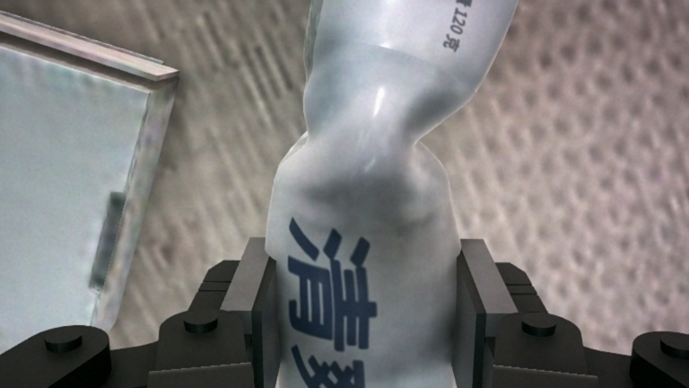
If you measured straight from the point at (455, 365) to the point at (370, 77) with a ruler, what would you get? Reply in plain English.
Roughly 5.7 cm.

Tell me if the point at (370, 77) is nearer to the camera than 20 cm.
Yes

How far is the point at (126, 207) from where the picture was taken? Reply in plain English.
Roughly 22.9 cm.

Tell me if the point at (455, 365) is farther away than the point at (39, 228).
No

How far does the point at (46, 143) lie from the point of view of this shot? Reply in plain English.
It's 21.8 cm away.

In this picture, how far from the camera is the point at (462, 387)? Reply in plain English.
About 13.4 cm from the camera.

